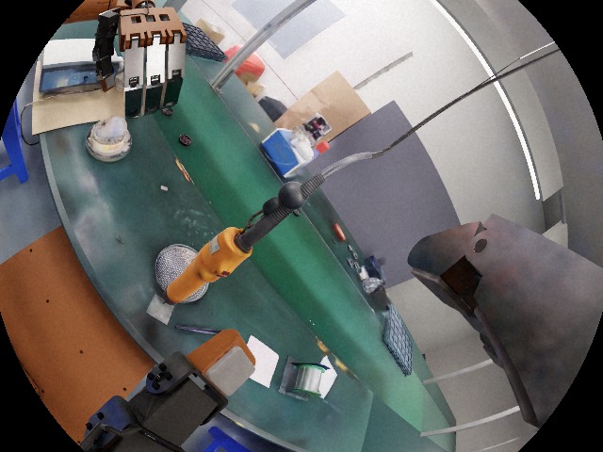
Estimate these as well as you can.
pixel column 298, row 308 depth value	0.580 meters
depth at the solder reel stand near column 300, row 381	0.396 meters
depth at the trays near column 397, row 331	1.010 meters
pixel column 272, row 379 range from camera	0.397 meters
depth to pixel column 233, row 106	0.813 meters
